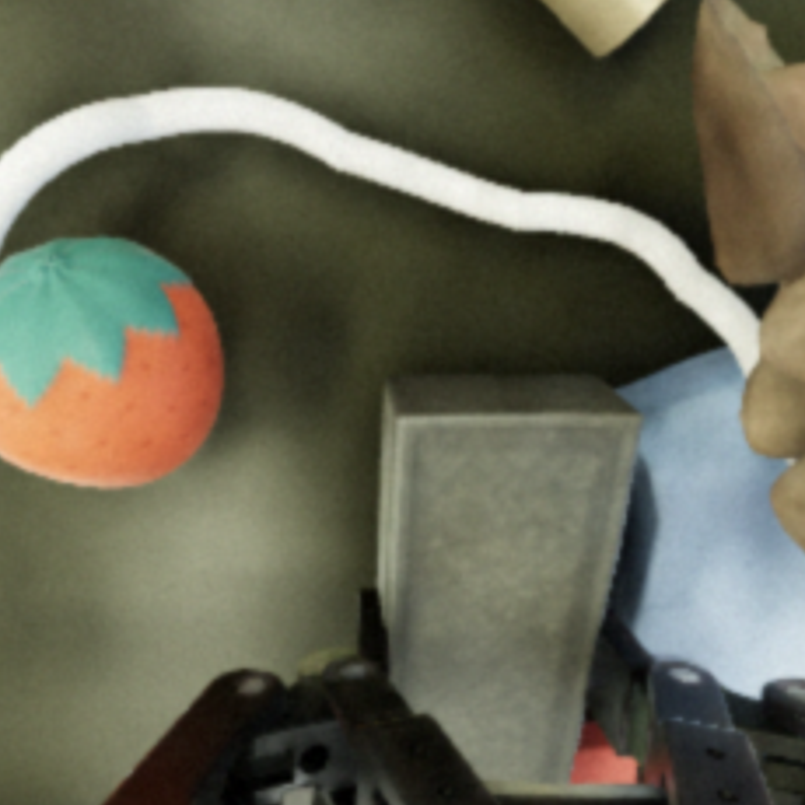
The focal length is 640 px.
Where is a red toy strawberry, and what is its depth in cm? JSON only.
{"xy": [138, 376], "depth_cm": 10.4}
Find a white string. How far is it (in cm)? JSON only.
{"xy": [474, 194], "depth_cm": 12.2}
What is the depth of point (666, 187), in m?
0.135
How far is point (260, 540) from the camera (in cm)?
16.6
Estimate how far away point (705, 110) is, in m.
0.083
